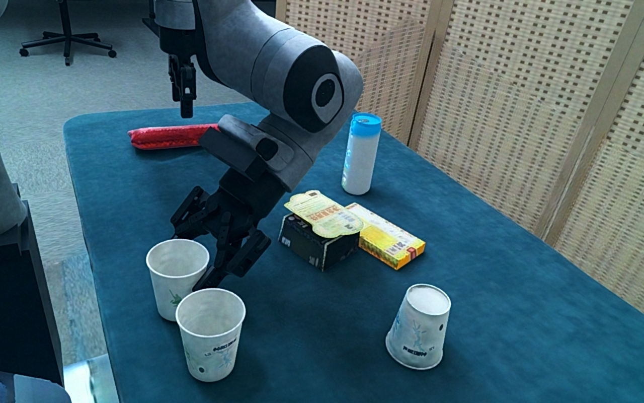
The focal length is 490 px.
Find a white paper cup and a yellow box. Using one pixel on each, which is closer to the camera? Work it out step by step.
White paper cup: pixel (431, 304), depth ≈ 57.4 cm
Yellow box: pixel (405, 249), depth ≈ 76.2 cm
Depths: 57.4 < 76.2
Closer to the camera: white paper cup
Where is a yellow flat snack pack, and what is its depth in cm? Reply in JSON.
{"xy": [331, 221], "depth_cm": 72.9}
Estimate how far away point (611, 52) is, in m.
1.150
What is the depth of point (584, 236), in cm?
132.3
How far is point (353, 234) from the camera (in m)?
0.749
